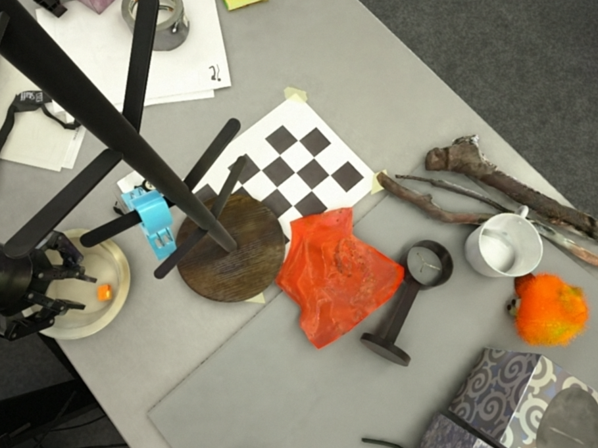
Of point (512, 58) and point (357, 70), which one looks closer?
point (357, 70)

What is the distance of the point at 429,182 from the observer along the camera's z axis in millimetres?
627

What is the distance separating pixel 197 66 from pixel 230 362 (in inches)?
19.68

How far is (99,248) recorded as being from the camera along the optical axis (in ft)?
1.909

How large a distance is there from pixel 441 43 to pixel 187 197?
158.2 centimetres

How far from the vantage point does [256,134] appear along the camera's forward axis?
2.126 feet

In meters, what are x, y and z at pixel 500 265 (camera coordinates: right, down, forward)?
(0.314, 0.064, 0.591)

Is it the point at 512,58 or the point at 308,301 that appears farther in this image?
the point at 512,58

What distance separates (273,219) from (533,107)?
4.582ft

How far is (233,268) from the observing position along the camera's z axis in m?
0.581

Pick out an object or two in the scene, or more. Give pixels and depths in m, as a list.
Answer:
- grey swirl tissue box (501,389): 0.468 m
- brown wooden sticks (472,163): 0.599 m
- paper sheets (35,139): 0.641 m
- crumpled orange-red sheet (323,260): 0.565 m

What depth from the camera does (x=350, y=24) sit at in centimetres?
70.4

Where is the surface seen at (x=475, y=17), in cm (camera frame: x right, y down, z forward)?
(74.1, -86.5, 159.4)

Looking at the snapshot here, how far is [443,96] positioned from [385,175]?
0.194 metres

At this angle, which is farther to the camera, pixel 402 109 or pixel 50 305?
pixel 402 109

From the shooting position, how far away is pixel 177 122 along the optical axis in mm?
654

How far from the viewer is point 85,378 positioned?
557mm

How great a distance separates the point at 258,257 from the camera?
0.585 meters
